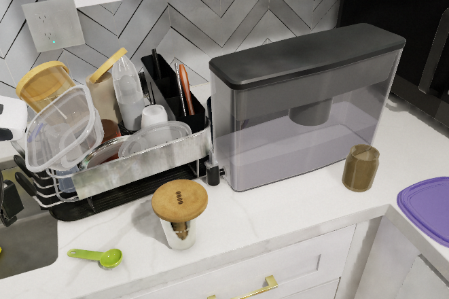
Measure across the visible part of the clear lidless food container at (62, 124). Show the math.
Real span ≈ 16.6 cm
Edges: (25, 163), (95, 108)
Span in the image = √((95 - 25)² + (163 - 108)²) = 89 px
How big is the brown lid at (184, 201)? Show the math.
Real span ≈ 9.6 cm
Edges: (151, 201), (207, 201)
Span in the image = 207 - 151 = 56 px
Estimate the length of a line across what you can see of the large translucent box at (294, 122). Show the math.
Real span ≈ 36.2 cm
Edges: (213, 132), (382, 112)
Span in the image = √((382 - 213)² + (132 - 112)²) = 170 px
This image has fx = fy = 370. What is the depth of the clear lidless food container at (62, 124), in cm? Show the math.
Depth = focal length × real span / span in the image = 370 × 16.6 / 89 = 69.0 cm
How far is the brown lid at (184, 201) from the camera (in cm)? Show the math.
Depth = focal length × real span / span in the image = 370 × 9.6 / 56 = 63.4 cm
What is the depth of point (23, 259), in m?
0.979
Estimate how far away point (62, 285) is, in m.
0.651
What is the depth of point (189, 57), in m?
1.103
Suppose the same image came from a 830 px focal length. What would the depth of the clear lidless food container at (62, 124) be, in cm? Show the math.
Depth = focal length × real span / span in the image = 830 × 16.6 / 89 = 154.8 cm
